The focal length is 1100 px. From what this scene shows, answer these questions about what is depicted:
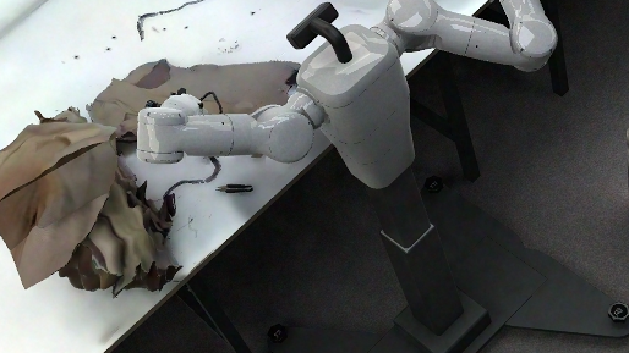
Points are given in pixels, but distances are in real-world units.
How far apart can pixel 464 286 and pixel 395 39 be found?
4.062ft

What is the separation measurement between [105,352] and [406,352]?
109.8cm

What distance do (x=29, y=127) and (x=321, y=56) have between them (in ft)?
2.712

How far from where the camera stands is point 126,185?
281.4 cm

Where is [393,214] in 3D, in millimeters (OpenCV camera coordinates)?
(202, 97, 2838)

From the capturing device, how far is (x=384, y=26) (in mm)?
2518

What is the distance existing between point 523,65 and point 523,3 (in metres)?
0.143

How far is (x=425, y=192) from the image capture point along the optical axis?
376.6cm

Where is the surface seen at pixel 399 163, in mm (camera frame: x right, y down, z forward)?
(207, -33, 2688)

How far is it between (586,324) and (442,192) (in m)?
0.681

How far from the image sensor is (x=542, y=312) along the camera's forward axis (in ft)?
11.151

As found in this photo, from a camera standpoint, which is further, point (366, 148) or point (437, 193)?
point (437, 193)

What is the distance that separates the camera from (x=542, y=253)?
11.531ft

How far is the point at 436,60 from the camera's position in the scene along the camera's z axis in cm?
331.6

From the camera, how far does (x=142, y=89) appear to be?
10.219 feet

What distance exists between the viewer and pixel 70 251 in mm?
2620

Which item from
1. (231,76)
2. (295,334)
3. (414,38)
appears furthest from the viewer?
(295,334)

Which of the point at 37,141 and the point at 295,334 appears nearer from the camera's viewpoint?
the point at 37,141

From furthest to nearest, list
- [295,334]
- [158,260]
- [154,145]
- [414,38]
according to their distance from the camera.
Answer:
1. [295,334]
2. [158,260]
3. [414,38]
4. [154,145]

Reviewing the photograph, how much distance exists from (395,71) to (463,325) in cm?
115.4

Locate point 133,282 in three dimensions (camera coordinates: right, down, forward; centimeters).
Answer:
(-45.4, 26.8, 275.1)

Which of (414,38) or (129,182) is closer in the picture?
(414,38)

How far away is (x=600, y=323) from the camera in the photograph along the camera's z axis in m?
3.330
